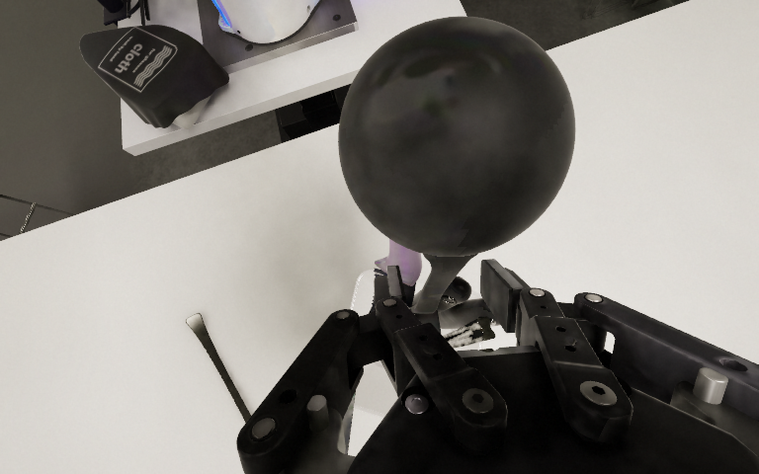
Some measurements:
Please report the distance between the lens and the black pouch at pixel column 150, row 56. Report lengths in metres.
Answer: 0.451 m
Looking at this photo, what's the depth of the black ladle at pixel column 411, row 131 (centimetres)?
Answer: 9.2 cm
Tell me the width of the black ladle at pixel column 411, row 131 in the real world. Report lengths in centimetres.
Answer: 8.1 cm
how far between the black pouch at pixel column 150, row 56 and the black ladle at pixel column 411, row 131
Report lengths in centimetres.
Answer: 55.3 cm
